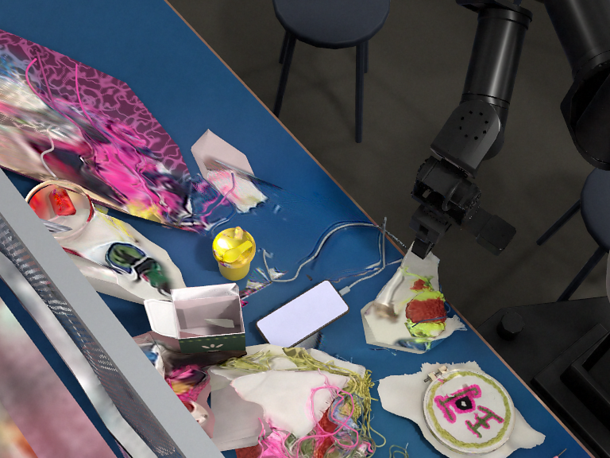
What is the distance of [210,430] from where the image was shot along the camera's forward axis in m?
1.591

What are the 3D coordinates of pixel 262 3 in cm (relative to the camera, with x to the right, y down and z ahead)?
(-13.0, -69.1, 302.8)

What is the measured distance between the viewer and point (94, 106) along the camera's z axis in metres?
1.932

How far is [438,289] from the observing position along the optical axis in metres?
1.785

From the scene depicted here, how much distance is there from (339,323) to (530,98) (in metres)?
1.424

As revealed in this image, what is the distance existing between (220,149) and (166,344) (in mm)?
448

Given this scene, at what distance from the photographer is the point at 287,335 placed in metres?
1.698

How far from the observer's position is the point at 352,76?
2.918m

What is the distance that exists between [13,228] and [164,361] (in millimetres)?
587

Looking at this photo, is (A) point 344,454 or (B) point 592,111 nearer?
(B) point 592,111

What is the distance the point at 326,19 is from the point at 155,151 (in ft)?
2.438

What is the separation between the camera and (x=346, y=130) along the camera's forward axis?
2.830 meters

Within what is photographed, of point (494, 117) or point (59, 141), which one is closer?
point (494, 117)

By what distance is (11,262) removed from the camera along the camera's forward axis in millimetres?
1478

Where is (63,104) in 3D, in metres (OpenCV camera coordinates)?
(-0.472, -0.244, 1.927)

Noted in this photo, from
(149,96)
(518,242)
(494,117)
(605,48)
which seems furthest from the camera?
(518,242)

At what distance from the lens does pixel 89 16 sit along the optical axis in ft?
6.689

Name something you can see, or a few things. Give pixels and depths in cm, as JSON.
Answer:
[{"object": "white cloth", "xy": [281, 406], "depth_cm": 158.3}, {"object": "embroidery hoop", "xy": [472, 423], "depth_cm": 165.1}, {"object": "pale pink scrap", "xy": [213, 151], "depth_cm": 189.7}, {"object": "perforated metal screen", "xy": [106, 335], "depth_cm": 103.4}]
